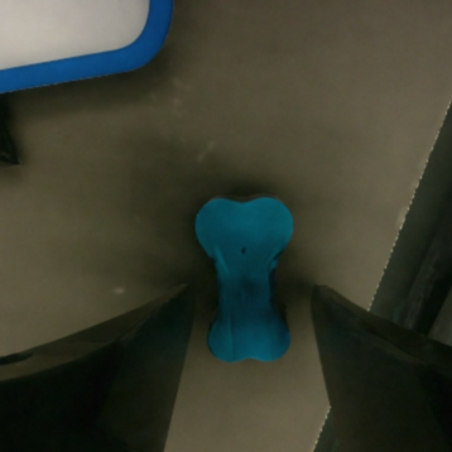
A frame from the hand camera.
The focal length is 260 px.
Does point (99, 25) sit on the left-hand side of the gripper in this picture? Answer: Yes.
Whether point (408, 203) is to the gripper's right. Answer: Yes.
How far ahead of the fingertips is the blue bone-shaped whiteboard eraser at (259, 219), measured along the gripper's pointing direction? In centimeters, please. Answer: 0.6 cm.
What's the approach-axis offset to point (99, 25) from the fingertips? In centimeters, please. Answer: 2.4 cm.
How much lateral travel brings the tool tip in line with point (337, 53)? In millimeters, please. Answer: Right 33 mm.
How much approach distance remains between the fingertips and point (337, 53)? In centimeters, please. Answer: 5.0 cm.
